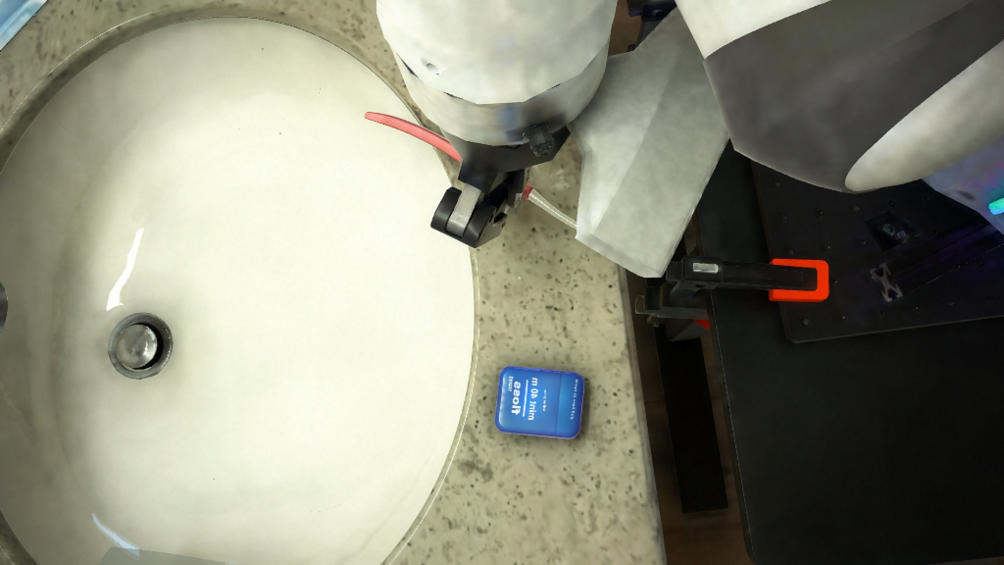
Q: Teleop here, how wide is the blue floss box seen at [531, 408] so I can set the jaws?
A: 52 mm
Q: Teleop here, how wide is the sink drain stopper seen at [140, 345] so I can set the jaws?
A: 36 mm
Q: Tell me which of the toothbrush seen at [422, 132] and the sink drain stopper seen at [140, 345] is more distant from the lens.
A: The sink drain stopper
